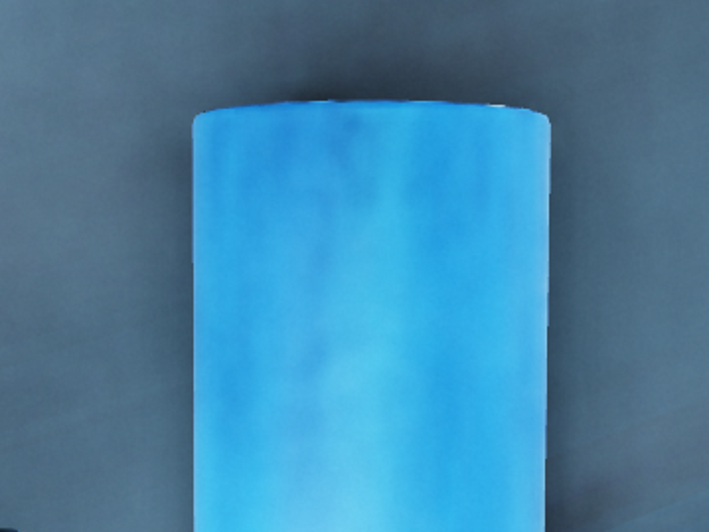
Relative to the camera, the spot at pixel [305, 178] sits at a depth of 118 mm.
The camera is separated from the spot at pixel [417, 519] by 118 mm.
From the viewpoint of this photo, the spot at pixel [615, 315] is 152 mm away.
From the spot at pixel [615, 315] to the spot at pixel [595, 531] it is 23 mm.
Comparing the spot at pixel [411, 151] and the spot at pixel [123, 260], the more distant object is the spot at pixel [123, 260].
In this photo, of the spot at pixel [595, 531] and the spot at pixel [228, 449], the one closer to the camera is the spot at pixel [228, 449].
